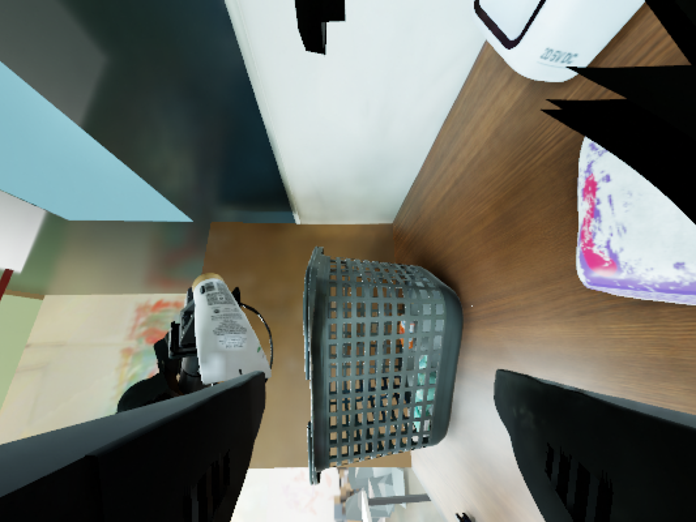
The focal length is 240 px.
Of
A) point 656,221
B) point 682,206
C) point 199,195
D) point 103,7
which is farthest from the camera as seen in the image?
point 199,195

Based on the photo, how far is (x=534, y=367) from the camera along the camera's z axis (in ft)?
0.915

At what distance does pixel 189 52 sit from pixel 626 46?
575mm

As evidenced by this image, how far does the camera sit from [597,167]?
170mm

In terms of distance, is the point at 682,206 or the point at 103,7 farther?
the point at 103,7

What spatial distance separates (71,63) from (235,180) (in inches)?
14.32

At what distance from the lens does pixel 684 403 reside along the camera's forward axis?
15.8cm

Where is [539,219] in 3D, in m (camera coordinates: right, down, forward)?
(0.219, -0.047, 0.272)

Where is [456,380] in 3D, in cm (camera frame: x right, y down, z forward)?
(20.8, 22.9, 46.0)

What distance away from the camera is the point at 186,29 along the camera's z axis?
0.388 meters

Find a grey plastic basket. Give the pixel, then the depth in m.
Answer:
(430, 294), 0.419 m

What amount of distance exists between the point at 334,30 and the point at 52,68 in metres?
0.516

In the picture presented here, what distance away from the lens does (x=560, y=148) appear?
246 mm

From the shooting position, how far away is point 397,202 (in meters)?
0.821

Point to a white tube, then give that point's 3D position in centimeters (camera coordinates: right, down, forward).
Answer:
(218, 332), at (-15.6, 8.6, 29.4)

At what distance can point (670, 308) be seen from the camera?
165 millimetres

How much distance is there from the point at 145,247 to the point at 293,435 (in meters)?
1.192

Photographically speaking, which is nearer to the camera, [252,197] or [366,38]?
[366,38]

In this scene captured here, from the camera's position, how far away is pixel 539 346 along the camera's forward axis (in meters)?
0.272
